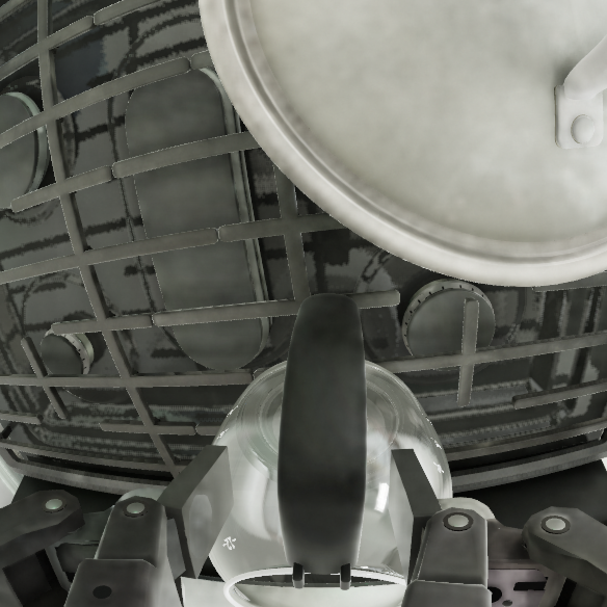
<question>How far back from the lens is the spot at (101,406)? Use millimetres.</question>
<answer>376 mm from the camera.</answer>
<question>depth of the spot at (19,291)
Use millimetres.</question>
<answer>It's about 325 mm away.</answer>
<question>Next: depth of the spot at (2,138) minus depth of the spot at (467,215). Use millimetres.</question>
<answer>Looks like 87 mm.</answer>
<question>The spot at (594,66) is it farther from camera than the spot at (140,286)? Return a boolean.</question>
<answer>false</answer>
<question>Estimate the distance from the camera to the spot at (71,318). Use millimetres.</question>
<answer>Somewhere near 325 mm.</answer>
<question>How far would I have to move to get from the spot at (467,215) to the spot at (2,138) in a straight line? Use millimetres.</question>
<answer>Just about 297 mm.</answer>
